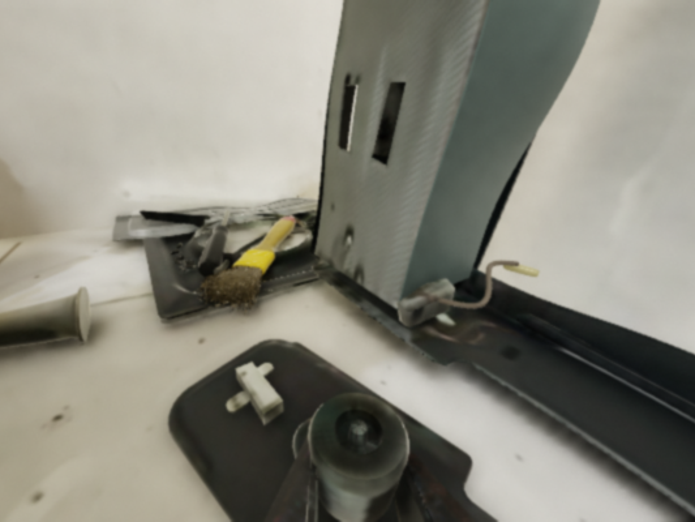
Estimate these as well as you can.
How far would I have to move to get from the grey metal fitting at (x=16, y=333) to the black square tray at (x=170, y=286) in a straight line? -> Approx. 84 mm
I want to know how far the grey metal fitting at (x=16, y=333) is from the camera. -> Approx. 149 mm
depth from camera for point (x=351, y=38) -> Approx. 143 mm
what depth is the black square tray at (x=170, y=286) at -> Approx. 217 mm
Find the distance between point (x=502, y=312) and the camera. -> Approx. 205 mm
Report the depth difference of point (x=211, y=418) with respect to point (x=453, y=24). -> Approx. 20 mm
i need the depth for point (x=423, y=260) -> Approx. 155 mm
